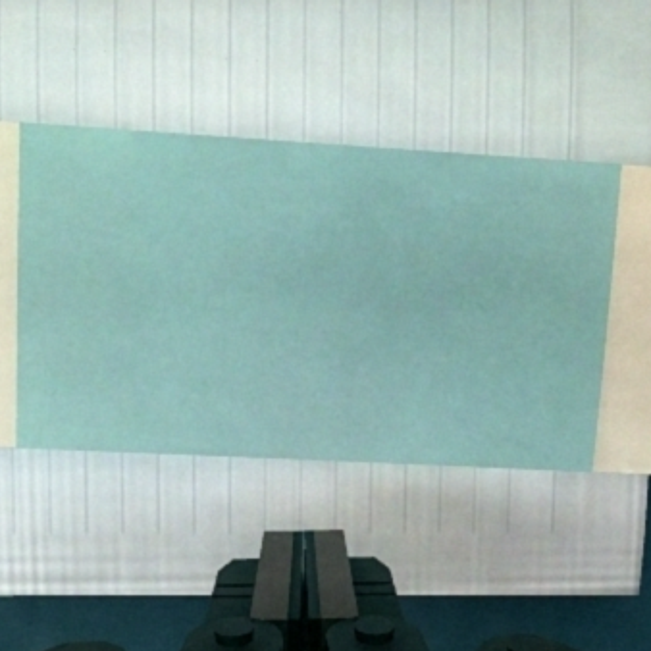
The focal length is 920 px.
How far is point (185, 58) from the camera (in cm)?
19.4
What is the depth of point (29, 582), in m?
0.206
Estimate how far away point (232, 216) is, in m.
0.196
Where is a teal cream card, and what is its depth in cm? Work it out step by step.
Position in the image: (16, 253)
Opposite edges: (178, 454), (200, 135)
Size in pixels = √((200 − 178)² + (454 − 135)²) = 320 px
Actual size ≈ 6.9 cm
Distance from the camera = focal length × actual size / size in pixels = 920 × 6.9 / 320 = 19.8 cm
